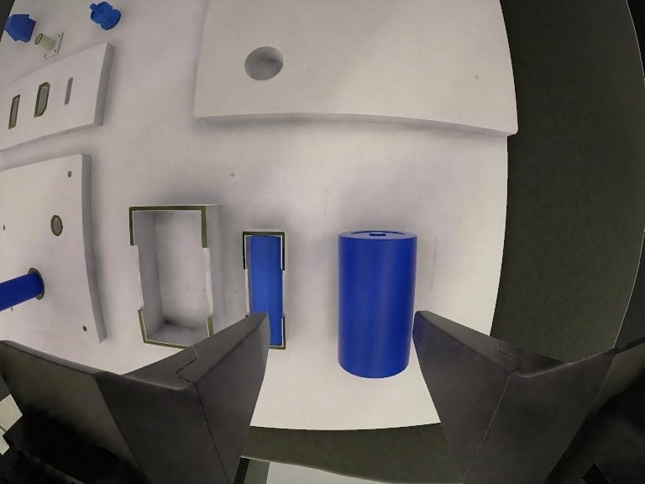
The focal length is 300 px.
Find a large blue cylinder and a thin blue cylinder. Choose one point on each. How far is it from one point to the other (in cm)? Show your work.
Large blue cylinder: pixel (379, 259), depth ≈ 10.7 cm
Thin blue cylinder: pixel (270, 249), depth ≈ 12.4 cm
Offset in the image plane ≈ 4.2 cm
Depth offset = 12.4 − 10.7 = 1.7 cm
Total distance = √(offset in the image plane² + depth offset²) = √(4.2² + 1.7²) = 4.5 cm
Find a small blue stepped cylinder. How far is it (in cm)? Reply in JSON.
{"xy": [111, 16], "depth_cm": 11.1}
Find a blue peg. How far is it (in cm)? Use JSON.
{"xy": [21, 284], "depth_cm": 11.5}
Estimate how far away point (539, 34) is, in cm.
12.7
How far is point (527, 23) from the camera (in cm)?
12.6
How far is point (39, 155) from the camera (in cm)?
12.9
